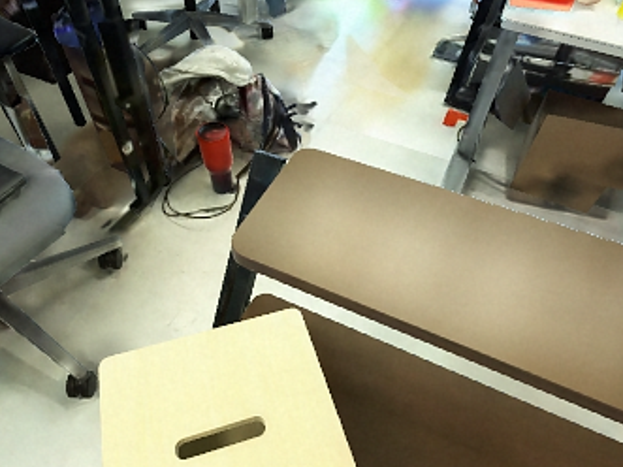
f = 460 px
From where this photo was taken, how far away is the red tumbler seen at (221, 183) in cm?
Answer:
150.9
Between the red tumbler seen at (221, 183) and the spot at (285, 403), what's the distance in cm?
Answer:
127.3
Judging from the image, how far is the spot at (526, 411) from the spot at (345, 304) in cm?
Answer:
21.1
